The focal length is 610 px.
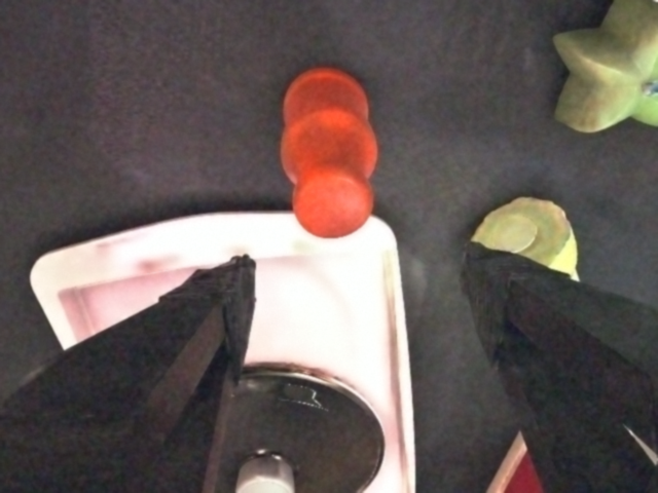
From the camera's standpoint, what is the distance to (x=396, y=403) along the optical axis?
0.30 metres

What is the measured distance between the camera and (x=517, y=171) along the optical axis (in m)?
0.24

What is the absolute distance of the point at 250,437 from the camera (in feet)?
0.95

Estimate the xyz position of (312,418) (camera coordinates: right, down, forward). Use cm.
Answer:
(-0.8, 8.2, 28.7)

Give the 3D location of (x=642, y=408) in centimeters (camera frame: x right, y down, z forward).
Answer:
(4.1, 2.1, 7.9)

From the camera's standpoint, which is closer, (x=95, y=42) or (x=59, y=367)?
(x=59, y=367)

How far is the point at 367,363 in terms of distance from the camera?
0.945ft

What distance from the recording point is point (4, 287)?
258 millimetres

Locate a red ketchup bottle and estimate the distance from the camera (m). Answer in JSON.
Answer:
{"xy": [325, 118], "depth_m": 0.176}

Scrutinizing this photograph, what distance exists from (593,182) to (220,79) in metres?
0.15

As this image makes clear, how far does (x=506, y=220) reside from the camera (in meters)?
0.24

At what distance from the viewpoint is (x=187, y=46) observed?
0.678 feet

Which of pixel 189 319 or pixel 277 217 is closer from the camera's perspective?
pixel 189 319

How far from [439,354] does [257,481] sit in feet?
0.34

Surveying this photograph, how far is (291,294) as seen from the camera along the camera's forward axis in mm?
263

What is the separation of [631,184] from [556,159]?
35mm

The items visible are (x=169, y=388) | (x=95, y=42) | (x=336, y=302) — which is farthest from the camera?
(x=336, y=302)

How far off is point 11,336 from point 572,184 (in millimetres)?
250
